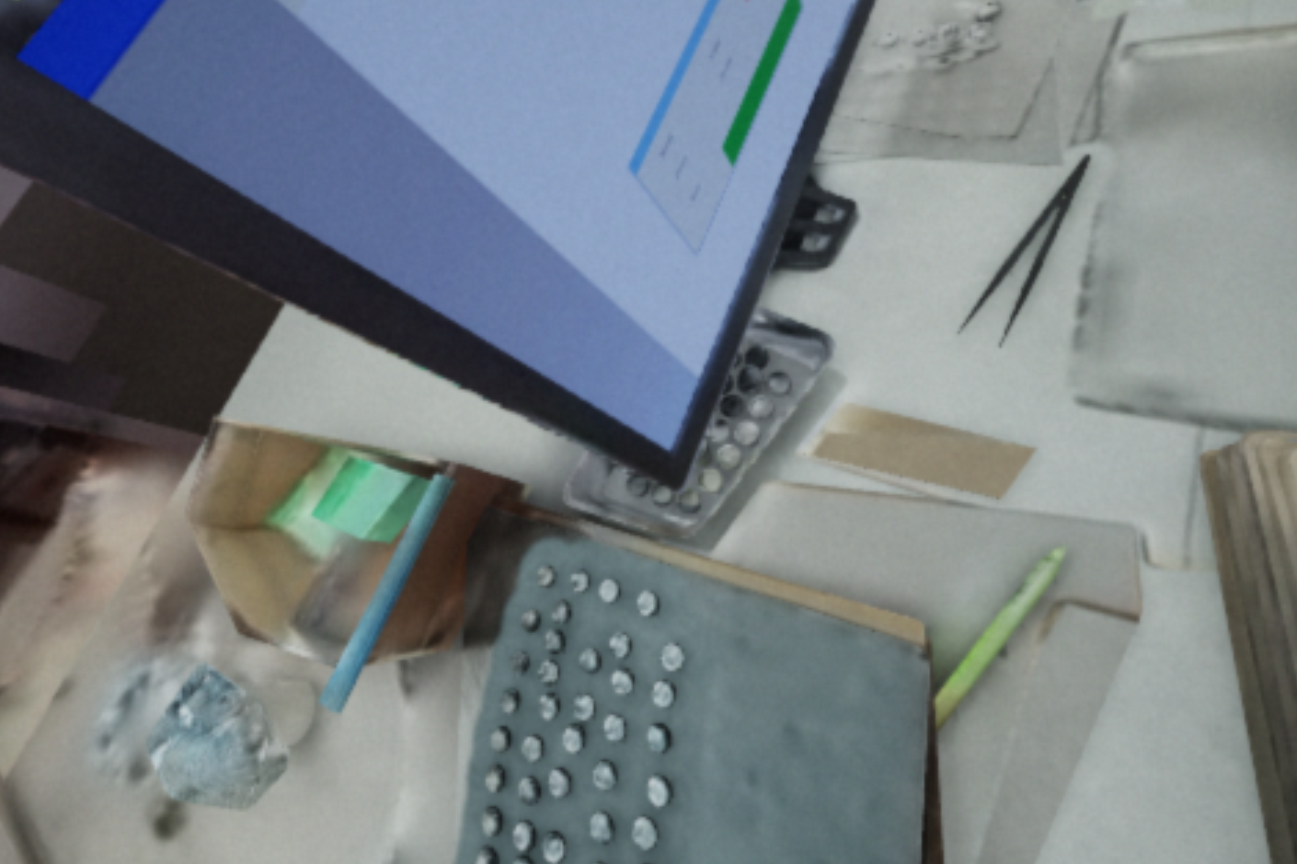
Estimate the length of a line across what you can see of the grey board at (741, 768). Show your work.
Physical size ~ 25.5 cm
Opposite edges: (458, 768), (938, 768)
Size in pixels = 938 - 458 = 480 px
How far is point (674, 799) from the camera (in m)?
0.253
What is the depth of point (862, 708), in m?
0.235
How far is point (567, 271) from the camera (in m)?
0.188
